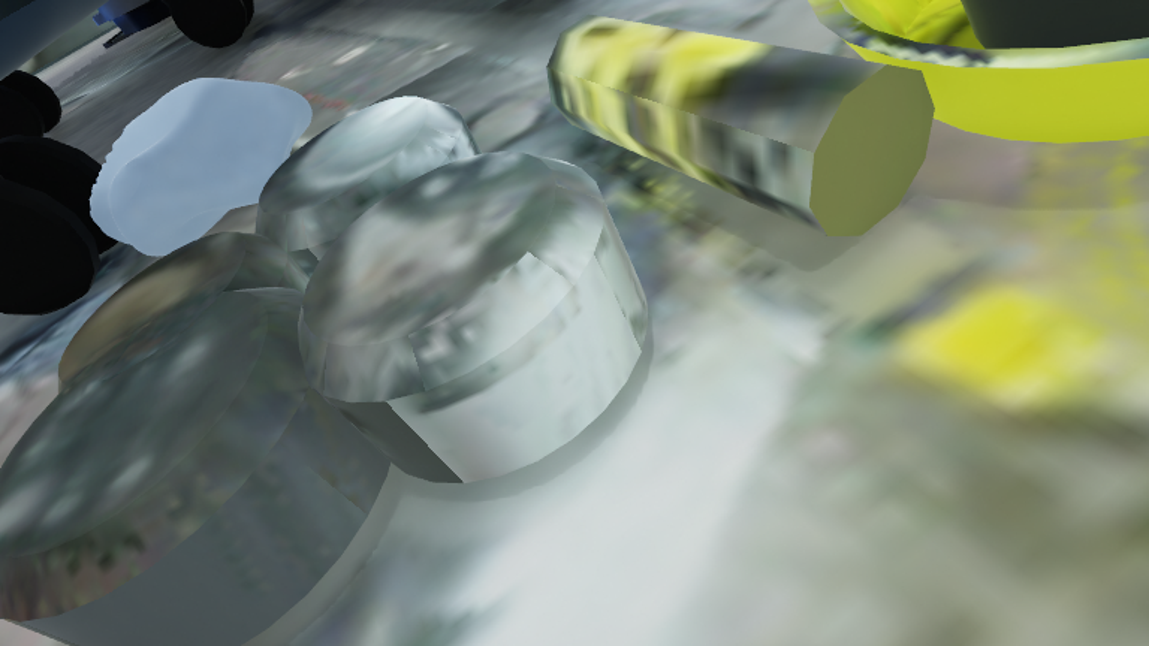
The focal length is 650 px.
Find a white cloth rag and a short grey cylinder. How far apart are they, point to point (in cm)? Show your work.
White cloth rag: at (198, 121), depth ≈ 20.4 cm
Short grey cylinder: at (489, 379), depth ≈ 7.9 cm
Offset in the image plane ≈ 12.9 cm
Depth offset = 20.4 − 7.9 = 12.5 cm
Distance = √(offset in the image plane² + depth offset²) = √(12.9² + 12.5²) = 18.0 cm
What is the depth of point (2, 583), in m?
0.08
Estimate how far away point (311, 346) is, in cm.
8.8
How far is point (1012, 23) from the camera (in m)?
0.10
